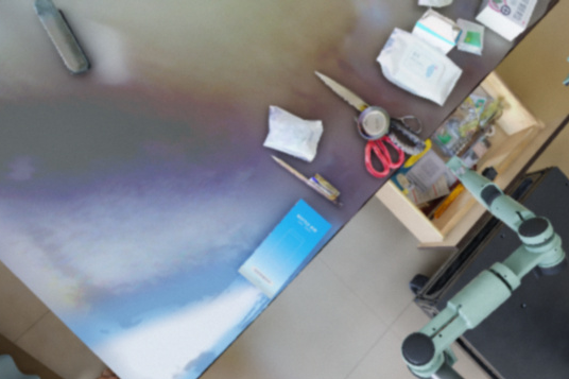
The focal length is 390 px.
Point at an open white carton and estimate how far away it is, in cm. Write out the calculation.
Location: (429, 23)
Opposite edges: (420, 19), (456, 42)
Span in the image = √((456 - 420)² + (42 - 19)²) = 43 px
True span ≈ 9.1 cm
Distance from the camera = focal length · true span / span in the image = 390 · 9.1 / 43 = 82.5 cm
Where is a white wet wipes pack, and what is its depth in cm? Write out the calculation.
Location: (406, 51)
Opposite edges: (384, 47), (453, 87)
Span in the image = √((453 - 384)² + (87 - 47)²) = 80 px
True span ≈ 17.1 cm
Distance from the camera = focal length · true span / span in the image = 390 · 17.1 / 80 = 83.4 cm
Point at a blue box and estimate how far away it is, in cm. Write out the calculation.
Location: (273, 264)
Opposite edges: (254, 284), (316, 211)
Span in the image = √((316 - 254)² + (284 - 211)²) = 96 px
True span ≈ 17.4 cm
Distance from the camera = focal length · true span / span in the image = 390 · 17.4 / 96 = 70.7 cm
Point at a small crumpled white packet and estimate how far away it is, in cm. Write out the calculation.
Location: (300, 131)
Opposite edges: (269, 126), (317, 142)
Span in the image = √((317 - 269)² + (142 - 126)²) = 51 px
True span ≈ 9.9 cm
Distance from the camera = focal length · true span / span in the image = 390 · 9.9 / 51 = 75.7 cm
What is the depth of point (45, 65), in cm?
72.4
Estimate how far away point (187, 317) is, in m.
0.726
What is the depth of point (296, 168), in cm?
79.2
